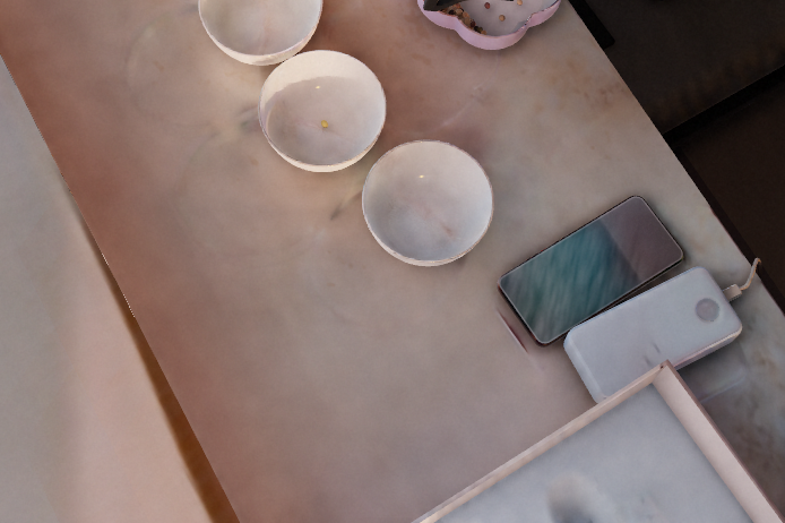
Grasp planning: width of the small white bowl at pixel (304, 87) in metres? 0.12 meters
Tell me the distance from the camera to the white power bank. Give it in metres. 1.19 meters
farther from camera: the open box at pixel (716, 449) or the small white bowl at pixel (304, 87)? the small white bowl
